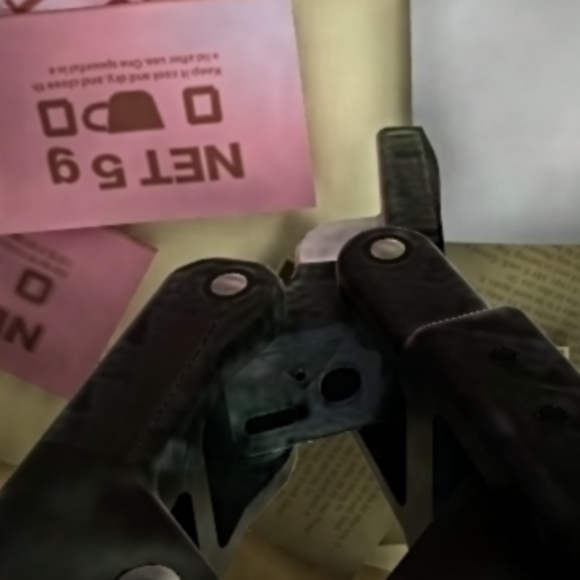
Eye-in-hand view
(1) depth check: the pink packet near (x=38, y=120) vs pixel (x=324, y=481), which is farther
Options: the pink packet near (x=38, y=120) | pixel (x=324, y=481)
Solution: pixel (x=324, y=481)
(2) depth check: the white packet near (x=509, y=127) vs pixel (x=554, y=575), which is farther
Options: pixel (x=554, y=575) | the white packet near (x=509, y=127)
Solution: the white packet near (x=509, y=127)
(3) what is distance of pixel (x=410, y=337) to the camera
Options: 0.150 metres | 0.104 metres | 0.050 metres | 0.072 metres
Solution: 0.104 metres
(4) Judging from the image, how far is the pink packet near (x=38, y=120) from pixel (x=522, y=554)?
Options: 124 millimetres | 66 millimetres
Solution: 124 millimetres
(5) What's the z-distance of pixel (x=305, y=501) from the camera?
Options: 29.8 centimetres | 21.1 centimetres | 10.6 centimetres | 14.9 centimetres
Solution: 21.1 centimetres
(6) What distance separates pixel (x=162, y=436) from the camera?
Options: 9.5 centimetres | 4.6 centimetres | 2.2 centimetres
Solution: 9.5 centimetres
